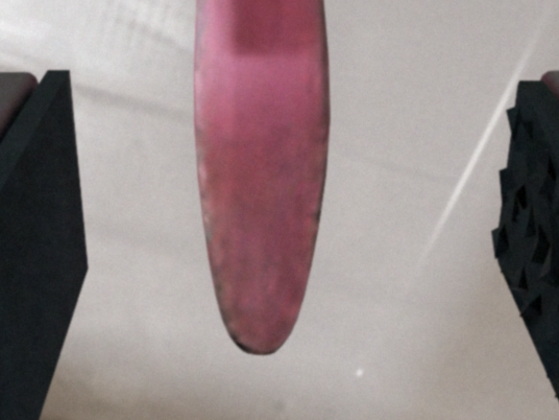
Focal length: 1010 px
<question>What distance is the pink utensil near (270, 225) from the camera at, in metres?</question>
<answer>It's 0.154m away.</answer>
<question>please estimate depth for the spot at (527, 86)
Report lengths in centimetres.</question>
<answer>Maybe 8.9cm.</answer>
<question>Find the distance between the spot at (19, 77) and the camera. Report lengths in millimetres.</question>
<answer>Somewhere near 88mm.</answer>
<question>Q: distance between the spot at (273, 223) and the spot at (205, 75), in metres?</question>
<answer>~0.025m</answer>
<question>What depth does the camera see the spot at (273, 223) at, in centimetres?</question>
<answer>The camera is 15.4cm from the spot at (273, 223).</answer>
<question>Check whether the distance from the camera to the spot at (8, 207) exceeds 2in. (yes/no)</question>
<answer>Yes</answer>
